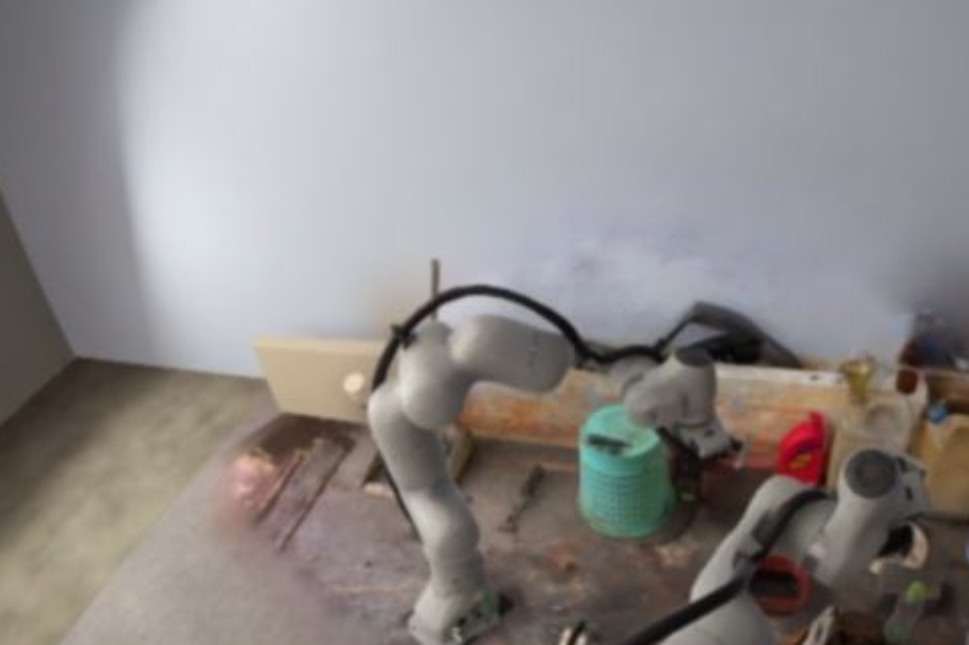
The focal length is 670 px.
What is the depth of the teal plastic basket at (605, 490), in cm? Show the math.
Physical size ≈ 21.0 cm
Edge pixels: (581, 470), (669, 470)
Apparent size = 669 - 581 = 88 px
Depth = focal length × physical size / apparent size = 670 × 21.0 / 88 = 159.9 cm
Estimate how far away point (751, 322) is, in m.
1.635
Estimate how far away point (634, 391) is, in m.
1.172
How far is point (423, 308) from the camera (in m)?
1.097
